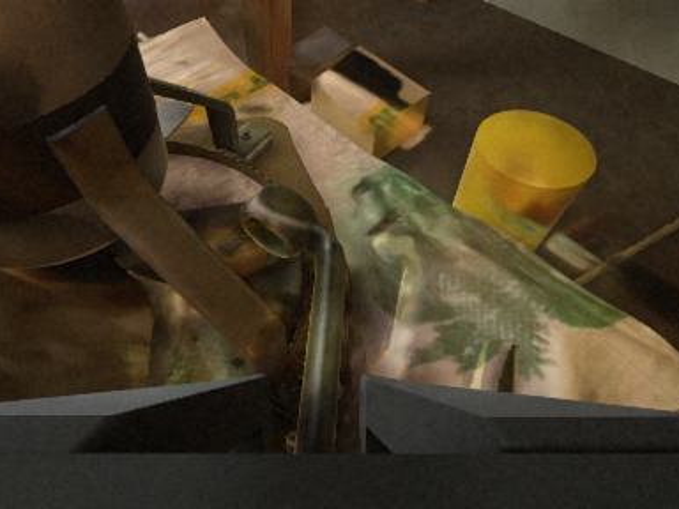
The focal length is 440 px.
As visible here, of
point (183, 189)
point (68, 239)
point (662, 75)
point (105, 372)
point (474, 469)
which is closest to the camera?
point (474, 469)

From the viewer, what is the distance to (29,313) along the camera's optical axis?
194mm

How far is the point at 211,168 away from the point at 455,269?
0.193 m

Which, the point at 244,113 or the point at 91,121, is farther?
the point at 244,113

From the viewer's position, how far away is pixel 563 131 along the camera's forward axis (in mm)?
560

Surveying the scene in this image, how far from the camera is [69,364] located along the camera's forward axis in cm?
19.5

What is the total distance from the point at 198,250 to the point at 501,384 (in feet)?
0.540

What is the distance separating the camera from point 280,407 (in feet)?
0.713

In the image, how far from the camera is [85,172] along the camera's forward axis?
144 millimetres

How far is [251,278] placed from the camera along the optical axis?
0.279m

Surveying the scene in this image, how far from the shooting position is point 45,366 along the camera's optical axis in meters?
0.189

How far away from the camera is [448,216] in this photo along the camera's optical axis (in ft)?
1.041

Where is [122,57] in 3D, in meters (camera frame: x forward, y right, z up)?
(0.149, -0.075, 0.068)

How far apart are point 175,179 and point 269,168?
7.1cm

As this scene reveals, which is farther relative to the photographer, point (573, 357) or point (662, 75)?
point (662, 75)

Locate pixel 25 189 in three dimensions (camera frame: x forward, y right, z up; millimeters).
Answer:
(141, -103, 21)
